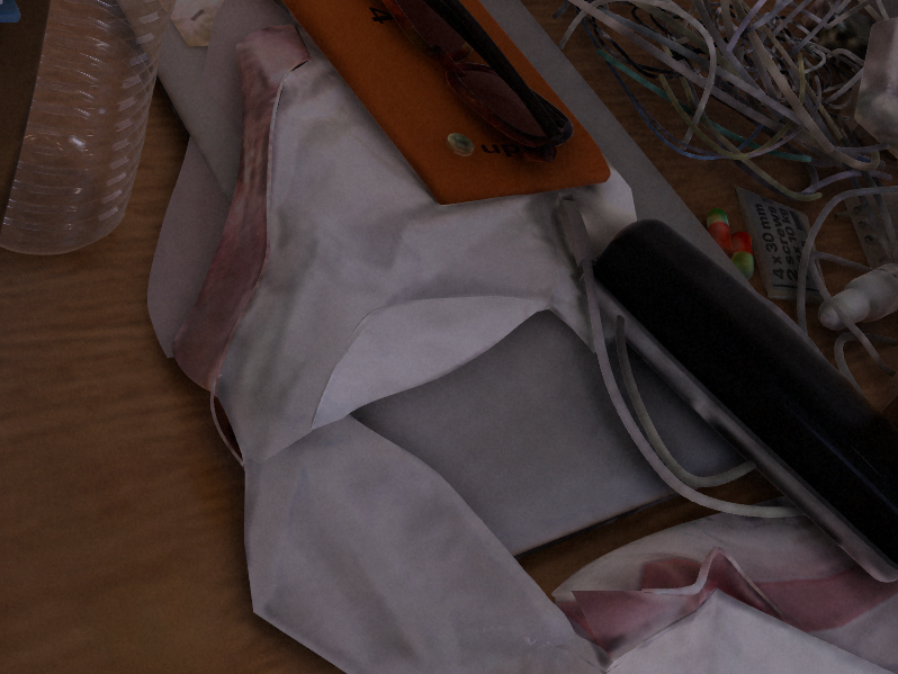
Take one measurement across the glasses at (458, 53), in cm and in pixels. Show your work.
Actual size ≈ 2.6 cm
Opposite edges: (442, 68), (485, 31)
Size in the image = √((485 − 442)² + (68 − 31)²) = 57 px
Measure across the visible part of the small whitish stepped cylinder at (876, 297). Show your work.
Actual size ≈ 2.2 cm
Opposite edges: (865, 273), (885, 315)
Size in the image = √((885 − 865)² + (315 − 273)²) = 47 px
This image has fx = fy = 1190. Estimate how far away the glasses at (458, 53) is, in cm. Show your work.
Depth = focal length × actual size ÷ size in the image = 1190 × 2.6 ÷ 57 = 54.3 cm
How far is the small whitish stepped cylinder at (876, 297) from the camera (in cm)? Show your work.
Depth = focal length × actual size ÷ size in the image = 1190 × 2.2 ÷ 47 = 55.7 cm
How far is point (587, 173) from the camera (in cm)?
52.1
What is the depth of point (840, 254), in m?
0.608
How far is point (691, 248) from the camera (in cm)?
48.7
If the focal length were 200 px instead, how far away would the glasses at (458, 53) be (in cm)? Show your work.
Depth = focal length × actual size ÷ size in the image = 200 × 2.6 ÷ 57 = 9.1 cm
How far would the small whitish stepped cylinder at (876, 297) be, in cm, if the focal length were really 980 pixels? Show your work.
Depth = focal length × actual size ÷ size in the image = 980 × 2.2 ÷ 47 = 45.9 cm
